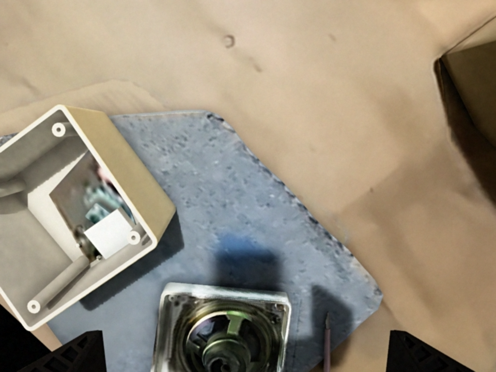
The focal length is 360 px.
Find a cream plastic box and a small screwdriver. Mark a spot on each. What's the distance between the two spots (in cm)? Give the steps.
Cream plastic box: at (57, 137), depth ≈ 23.8 cm
Small screwdriver: at (326, 366), depth ≈ 29.1 cm
Gap in the image plane ≈ 26.1 cm
Depth gap = 29.1 - 23.8 = 5.3 cm
Total distance = √(gap in the image plane² + depth gap²) = √(26.1² + 5.3²) = 26.6 cm
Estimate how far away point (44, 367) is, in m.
0.090
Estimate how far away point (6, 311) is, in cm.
61.0
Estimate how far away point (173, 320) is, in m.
0.279
